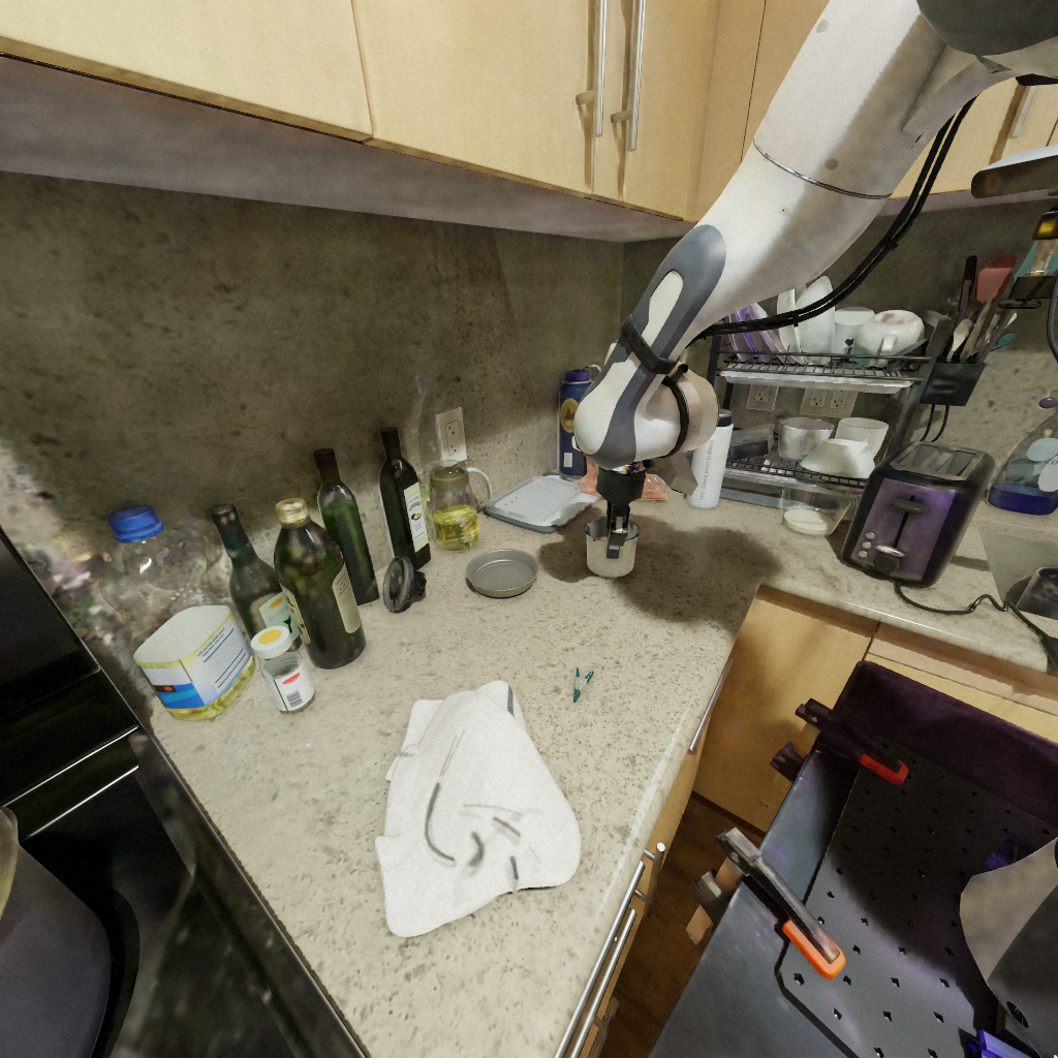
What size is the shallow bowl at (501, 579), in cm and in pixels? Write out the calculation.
Actual size ≈ 12.9 cm
Edges: (466, 573), (537, 573)
Apparent size = 537 - 466 = 71 px
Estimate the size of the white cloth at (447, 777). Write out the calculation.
Actual size ≈ 23.7 cm
Edges: (419, 699), (492, 900)
Apparent size = √((492 - 419)² + (900 - 699)²) = 214 px
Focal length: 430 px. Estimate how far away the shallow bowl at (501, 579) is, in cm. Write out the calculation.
Distance from the camera = focal length × actual size / apparent size = 430 × 12.9 / 71 = 78.1 cm
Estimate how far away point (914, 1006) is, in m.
0.32
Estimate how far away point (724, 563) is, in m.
0.83
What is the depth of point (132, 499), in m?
0.52
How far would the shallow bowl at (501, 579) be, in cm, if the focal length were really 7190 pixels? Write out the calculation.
Distance from the camera = focal length × actual size / apparent size = 7190 × 12.9 / 71 = 1306.4 cm
